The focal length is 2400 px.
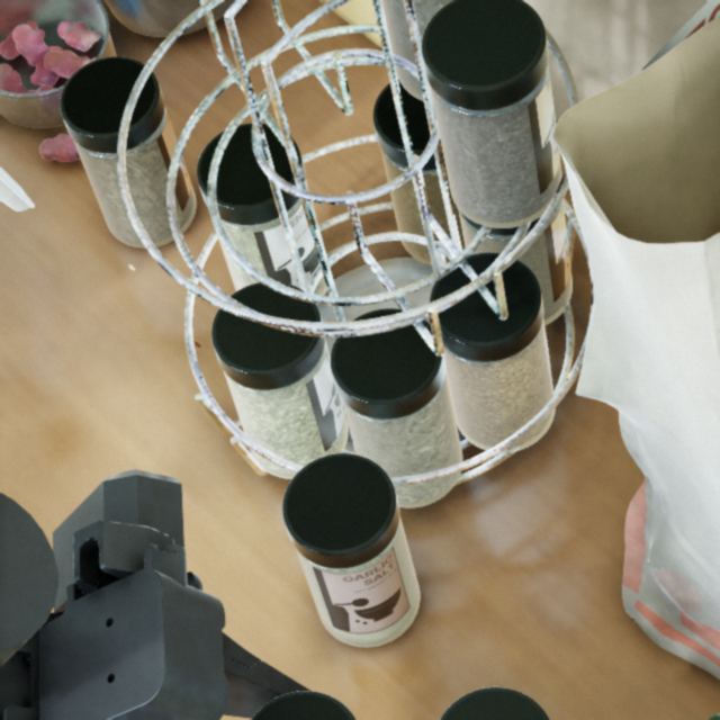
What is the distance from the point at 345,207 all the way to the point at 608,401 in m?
0.278

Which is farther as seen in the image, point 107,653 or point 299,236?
point 299,236

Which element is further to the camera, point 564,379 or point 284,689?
point 564,379

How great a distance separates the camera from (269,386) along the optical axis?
0.953 meters

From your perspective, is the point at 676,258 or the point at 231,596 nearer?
the point at 676,258

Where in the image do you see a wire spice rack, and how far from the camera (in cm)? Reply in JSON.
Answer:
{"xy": [396, 273], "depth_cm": 107.7}

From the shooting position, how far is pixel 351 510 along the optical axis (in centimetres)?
92.4

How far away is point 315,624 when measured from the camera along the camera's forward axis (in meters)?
1.001

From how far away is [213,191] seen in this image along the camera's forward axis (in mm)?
945

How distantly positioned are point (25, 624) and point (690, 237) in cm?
27.6

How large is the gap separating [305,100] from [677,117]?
0.365 metres

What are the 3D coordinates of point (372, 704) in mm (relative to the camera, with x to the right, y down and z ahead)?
(5, 141, 979)

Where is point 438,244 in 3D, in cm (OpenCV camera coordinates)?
(3.4, -5.0, 103.7)

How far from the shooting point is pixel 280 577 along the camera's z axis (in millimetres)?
1015

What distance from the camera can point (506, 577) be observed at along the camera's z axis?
3.282 ft

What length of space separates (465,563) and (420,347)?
0.112 metres

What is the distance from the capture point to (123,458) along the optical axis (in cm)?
105.6

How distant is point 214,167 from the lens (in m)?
0.951
